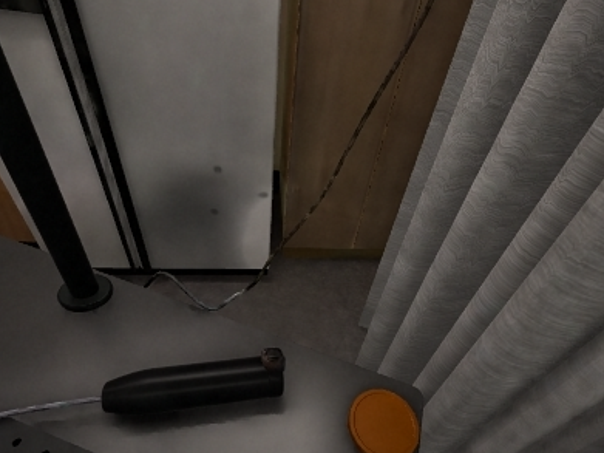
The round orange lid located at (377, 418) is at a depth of 294 millimetres.
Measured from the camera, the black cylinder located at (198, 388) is 280 millimetres away.
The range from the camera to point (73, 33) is 952 millimetres.
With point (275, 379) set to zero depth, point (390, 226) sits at 1291 millimetres.
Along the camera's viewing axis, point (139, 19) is 955 millimetres out.
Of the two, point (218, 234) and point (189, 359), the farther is point (218, 234).
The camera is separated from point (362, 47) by 1141 millimetres.
